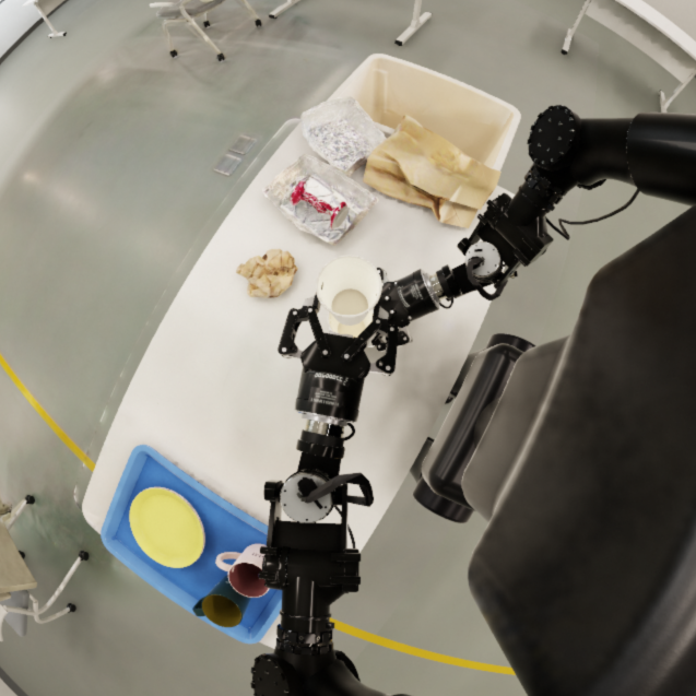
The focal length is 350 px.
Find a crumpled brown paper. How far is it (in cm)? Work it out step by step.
Position in the image: (278, 274)
Edge pixels: (247, 286), (294, 261)
Size in the image = √((294 − 247)² + (286 − 261)²) = 53 px
True size ≈ 10.8 cm
Distance from the camera = focal length × true size / size in the image = 350 × 10.8 / 53 = 71.3 cm
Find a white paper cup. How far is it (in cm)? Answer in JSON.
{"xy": [346, 282], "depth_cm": 49.5}
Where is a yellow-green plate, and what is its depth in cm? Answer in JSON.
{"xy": [160, 527], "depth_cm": 59.0}
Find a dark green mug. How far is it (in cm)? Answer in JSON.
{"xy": [217, 600], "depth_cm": 53.6}
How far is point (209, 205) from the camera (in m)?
1.579
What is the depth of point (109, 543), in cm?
57.0
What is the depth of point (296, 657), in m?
0.238
